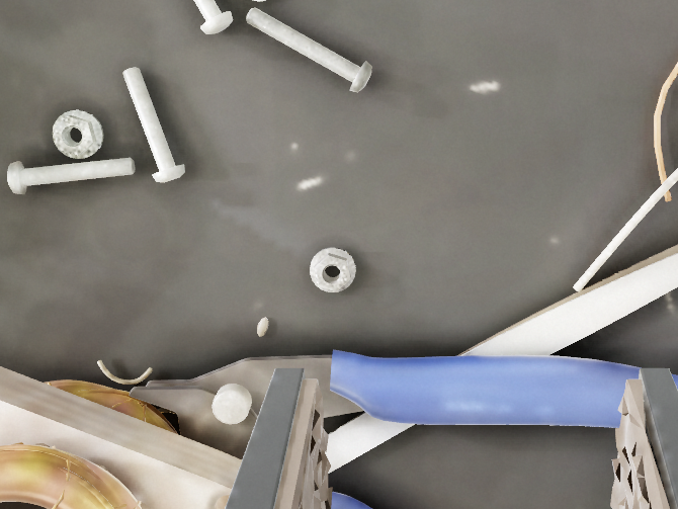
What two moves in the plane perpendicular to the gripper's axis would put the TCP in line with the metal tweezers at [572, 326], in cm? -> Right 2.3 cm, down 2.2 cm
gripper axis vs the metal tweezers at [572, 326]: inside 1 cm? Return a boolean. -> False
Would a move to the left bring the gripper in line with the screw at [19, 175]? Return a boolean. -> True
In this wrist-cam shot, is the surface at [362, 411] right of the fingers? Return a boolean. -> False
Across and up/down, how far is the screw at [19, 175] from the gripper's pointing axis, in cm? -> Left 8.8 cm, up 1.3 cm
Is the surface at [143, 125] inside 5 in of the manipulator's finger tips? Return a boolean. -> True
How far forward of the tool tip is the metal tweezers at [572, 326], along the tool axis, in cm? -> Approximately 6.0 cm
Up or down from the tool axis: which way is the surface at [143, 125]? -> Up
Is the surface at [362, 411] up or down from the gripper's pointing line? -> Down
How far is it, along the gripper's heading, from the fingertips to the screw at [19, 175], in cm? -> Approximately 6.1 cm
